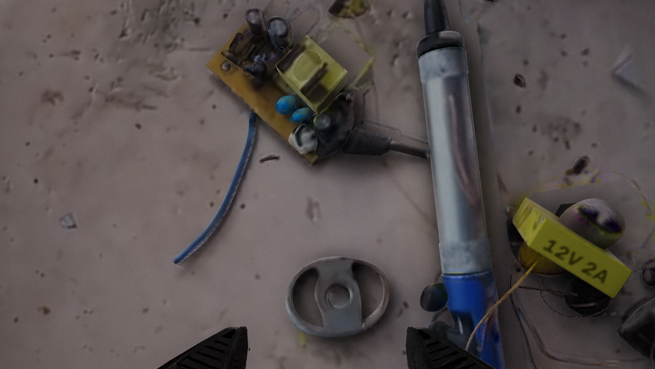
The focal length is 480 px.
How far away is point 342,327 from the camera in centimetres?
18.0

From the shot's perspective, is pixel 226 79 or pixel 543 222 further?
pixel 226 79

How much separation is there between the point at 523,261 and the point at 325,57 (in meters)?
0.105

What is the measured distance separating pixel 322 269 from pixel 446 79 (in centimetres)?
8.4

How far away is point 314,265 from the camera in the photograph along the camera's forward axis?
0.597 ft

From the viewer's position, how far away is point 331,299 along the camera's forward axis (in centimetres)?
18.2

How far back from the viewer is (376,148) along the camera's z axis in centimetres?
18.5

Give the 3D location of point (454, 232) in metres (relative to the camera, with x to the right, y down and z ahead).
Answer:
(0.046, 0.017, 0.172)

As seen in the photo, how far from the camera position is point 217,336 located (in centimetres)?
13.0

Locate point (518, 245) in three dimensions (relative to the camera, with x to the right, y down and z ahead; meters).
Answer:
(0.074, 0.024, 0.185)

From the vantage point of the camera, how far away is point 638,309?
0.588 feet

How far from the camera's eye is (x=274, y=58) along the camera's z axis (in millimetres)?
194

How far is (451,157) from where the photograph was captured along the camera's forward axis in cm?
17.4

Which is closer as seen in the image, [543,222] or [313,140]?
[543,222]

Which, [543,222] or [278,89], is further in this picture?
[278,89]

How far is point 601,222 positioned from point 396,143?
7.7cm

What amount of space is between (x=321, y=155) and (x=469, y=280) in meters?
0.071
